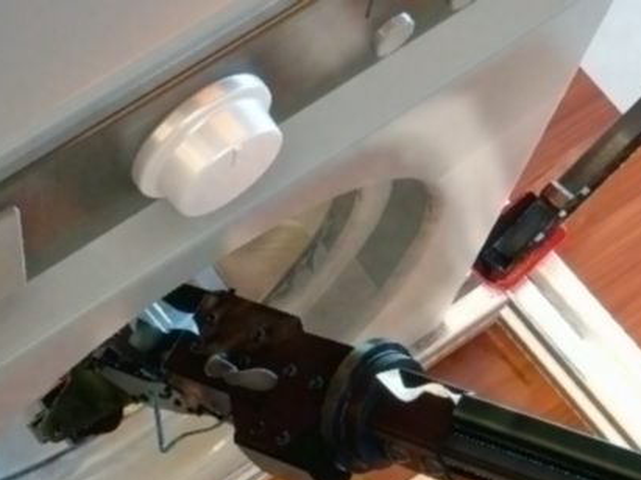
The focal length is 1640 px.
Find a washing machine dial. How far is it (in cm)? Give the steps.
Position in the image: (216, 165)
Edges: (161, 197), (268, 90)
Apparent size = sqrt((268 - 161)^2 + (197 - 90)^2) = 151 px
Physical size: about 4.6 cm
Depth = focal length * physical size / apparent size = 1640 * 4.6 / 151 = 50.0 cm
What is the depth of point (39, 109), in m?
0.441
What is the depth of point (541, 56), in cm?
61.9
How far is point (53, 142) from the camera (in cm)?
45.6
